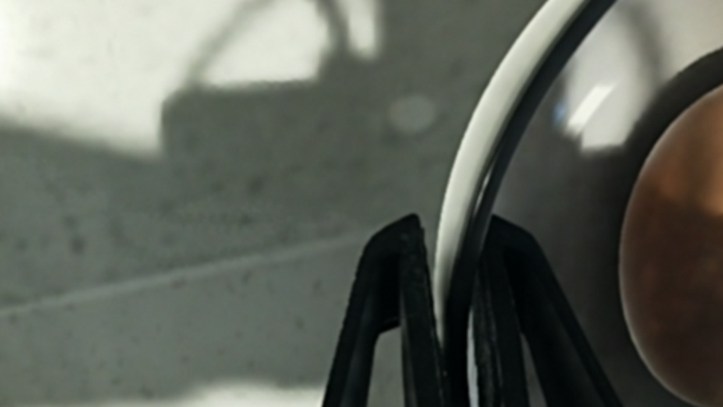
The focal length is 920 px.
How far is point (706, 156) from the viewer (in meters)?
0.129

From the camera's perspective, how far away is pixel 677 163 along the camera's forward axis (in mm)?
133

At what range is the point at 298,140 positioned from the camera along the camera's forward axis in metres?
0.213

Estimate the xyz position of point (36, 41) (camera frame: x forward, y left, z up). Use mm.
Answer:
(196, 67, 33)

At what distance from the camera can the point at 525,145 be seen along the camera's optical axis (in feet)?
0.480

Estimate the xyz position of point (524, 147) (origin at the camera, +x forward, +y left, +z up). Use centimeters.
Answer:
(14.6, -2.6, 0.9)

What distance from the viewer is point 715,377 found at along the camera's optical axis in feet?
0.437

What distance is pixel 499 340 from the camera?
0.096 m

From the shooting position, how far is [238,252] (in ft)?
0.713

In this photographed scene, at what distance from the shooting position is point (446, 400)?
8.9 centimetres

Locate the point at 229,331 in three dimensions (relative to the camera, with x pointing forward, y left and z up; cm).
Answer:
(22.2, 3.2, -3.1)

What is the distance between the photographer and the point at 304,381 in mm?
230
